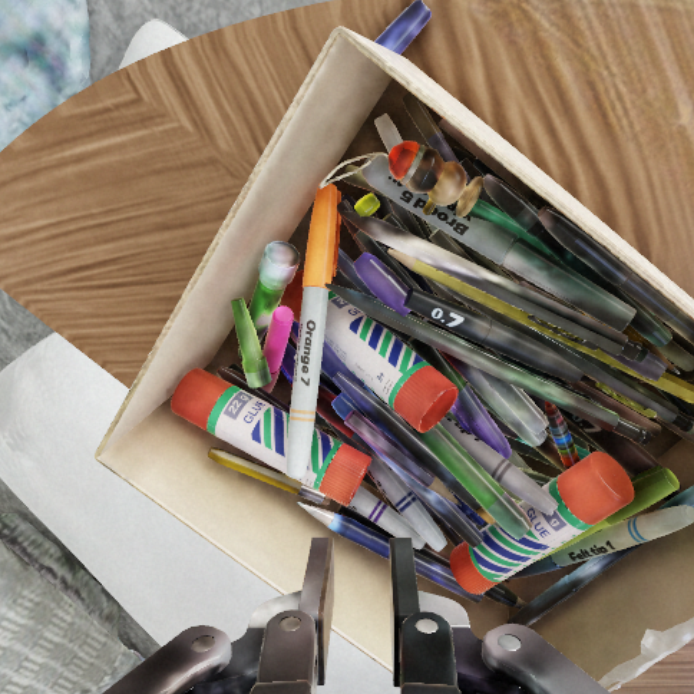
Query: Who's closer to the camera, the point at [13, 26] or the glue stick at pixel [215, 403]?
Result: The glue stick at pixel [215, 403] is nearer the lens.
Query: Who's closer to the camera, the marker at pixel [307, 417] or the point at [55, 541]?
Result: The marker at pixel [307, 417] is nearer the lens.
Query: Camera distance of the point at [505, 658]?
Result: Depth: 12.8 centimetres.
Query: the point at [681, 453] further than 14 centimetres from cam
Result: yes
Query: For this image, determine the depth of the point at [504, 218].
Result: 23.4 centimetres.
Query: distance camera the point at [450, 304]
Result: Close to 25.1 centimetres.
